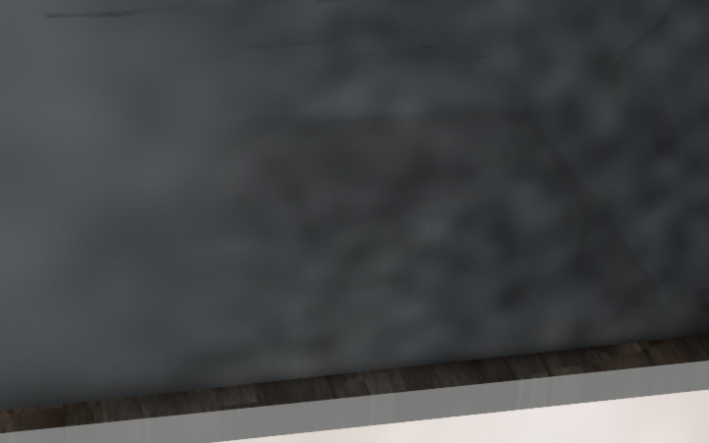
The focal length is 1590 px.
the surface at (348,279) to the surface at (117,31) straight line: 0.91m.
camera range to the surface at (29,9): 3.46m.
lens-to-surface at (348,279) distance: 4.04m.
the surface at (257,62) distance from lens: 3.66m.
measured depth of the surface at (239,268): 3.94m.
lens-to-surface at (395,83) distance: 3.78m.
